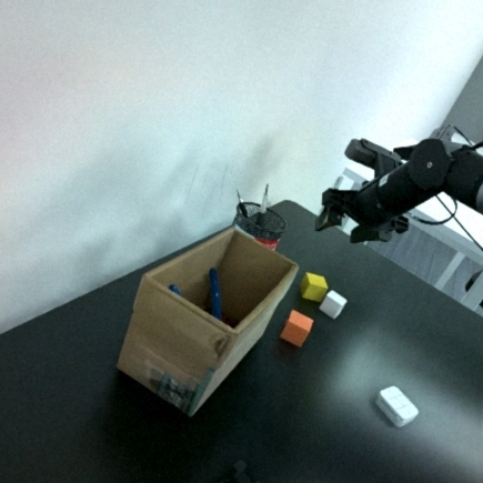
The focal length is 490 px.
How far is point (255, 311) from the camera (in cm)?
50.6
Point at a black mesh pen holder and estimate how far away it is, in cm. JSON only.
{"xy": [272, 243], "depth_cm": 78.9}
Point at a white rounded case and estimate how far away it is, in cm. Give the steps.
Position in the image: (396, 404)
Edges: (382, 389), (410, 421)
Size in the image = √((410 - 382)² + (421 - 389)²) = 43 px
Physical size ≈ 5.7 cm
Depth = focal length × physical size / size in the image = 490 × 5.7 / 43 = 65.0 cm
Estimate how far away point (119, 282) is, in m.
0.67
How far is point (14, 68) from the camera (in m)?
0.39
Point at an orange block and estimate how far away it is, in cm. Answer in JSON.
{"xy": [289, 332], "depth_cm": 71.5}
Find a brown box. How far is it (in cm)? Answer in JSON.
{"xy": [189, 370], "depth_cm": 50.2}
